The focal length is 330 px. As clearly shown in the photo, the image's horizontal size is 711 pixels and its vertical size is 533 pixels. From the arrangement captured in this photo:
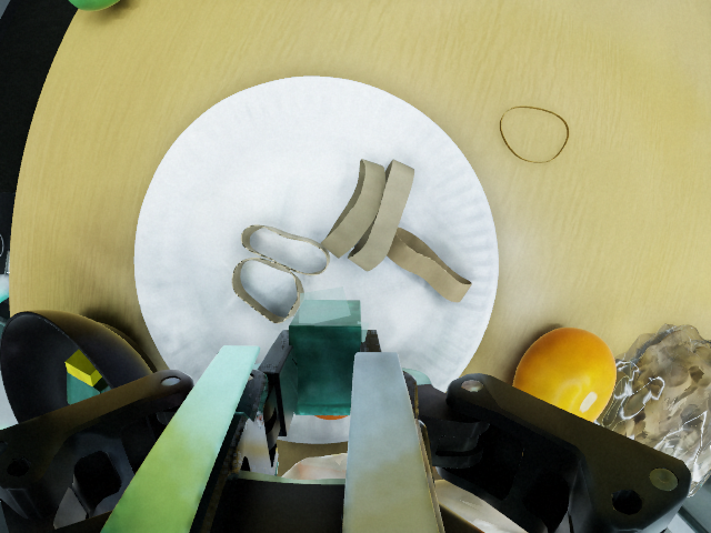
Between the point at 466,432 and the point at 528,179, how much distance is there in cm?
18.0

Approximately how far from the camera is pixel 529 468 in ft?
0.161

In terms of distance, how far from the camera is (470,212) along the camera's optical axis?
17.5cm

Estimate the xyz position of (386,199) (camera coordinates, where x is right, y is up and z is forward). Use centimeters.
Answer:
(1.6, 3.5, 16.5)

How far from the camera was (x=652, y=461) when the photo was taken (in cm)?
3.1

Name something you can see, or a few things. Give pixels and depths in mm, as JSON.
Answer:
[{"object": "green block", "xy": [326, 315], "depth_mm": 103}, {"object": "wide rubber band", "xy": [364, 192], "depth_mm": 163}]

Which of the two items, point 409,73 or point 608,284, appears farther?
point 608,284

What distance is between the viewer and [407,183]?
16.5 cm

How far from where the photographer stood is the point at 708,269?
0.656ft

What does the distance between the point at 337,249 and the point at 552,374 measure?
0.469 feet

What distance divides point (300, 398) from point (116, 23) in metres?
0.310

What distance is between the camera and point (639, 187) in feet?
0.618

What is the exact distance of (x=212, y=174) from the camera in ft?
0.585

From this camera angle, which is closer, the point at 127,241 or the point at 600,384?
the point at 600,384

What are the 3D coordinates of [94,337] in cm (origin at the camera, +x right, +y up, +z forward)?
(-15.4, -4.2, 14.6)

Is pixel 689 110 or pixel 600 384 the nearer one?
pixel 600 384

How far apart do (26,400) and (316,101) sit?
1.079ft

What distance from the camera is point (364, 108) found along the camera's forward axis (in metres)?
0.164
